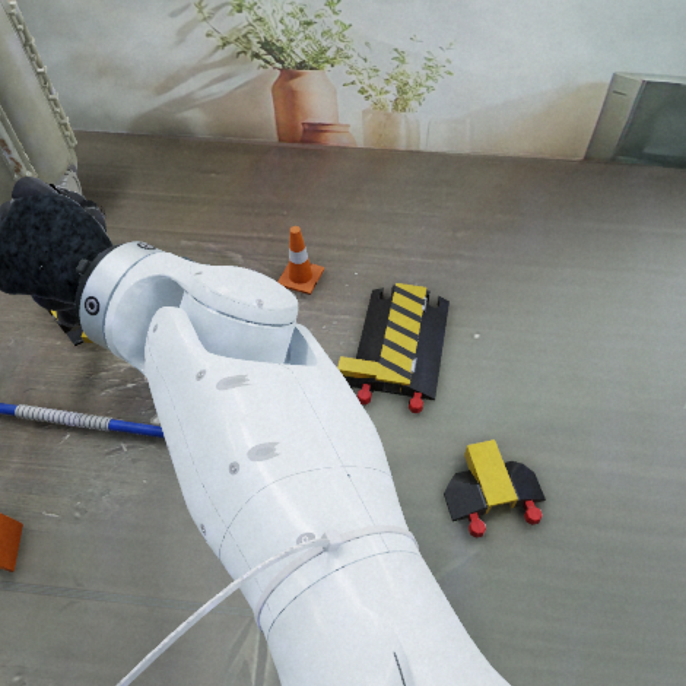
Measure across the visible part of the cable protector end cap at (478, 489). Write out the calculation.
Actual size ~ 8.6 cm
Edge pixels: (445, 497), (535, 477)
Size in pixels = sqrt((535 - 445)**2 + (497 - 477)**2) = 92 px
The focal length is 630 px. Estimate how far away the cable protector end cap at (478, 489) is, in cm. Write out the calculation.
Distance = focal length * actual size / size in pixels = 630 * 8.6 / 92 = 58.9 cm
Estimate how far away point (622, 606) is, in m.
0.517
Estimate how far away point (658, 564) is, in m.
0.536
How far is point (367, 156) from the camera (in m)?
0.851
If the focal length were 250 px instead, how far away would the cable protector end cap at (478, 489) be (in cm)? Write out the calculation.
Distance = focal length * actual size / size in pixels = 250 * 8.6 / 92 = 23.4 cm
